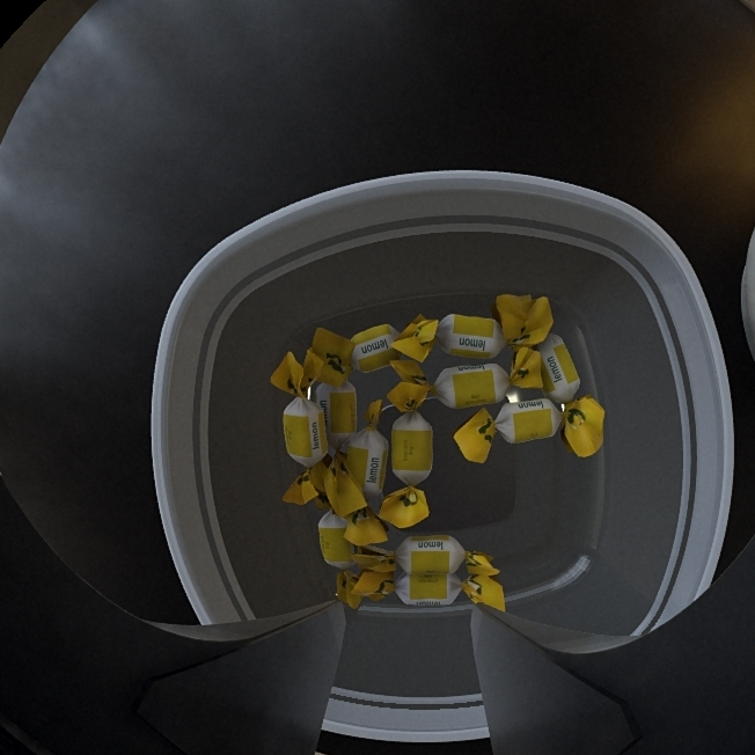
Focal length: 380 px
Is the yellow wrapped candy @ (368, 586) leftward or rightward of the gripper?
left
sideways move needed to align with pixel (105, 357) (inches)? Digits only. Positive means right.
-6.3
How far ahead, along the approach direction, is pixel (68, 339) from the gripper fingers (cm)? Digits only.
7.2
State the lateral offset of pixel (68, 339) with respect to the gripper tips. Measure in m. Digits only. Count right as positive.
-0.198
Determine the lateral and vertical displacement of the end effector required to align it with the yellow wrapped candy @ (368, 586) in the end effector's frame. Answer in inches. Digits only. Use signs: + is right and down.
-0.6, 0.4
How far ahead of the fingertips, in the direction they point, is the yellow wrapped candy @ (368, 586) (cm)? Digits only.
2.2
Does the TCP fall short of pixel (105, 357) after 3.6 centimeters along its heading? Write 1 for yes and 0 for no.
1
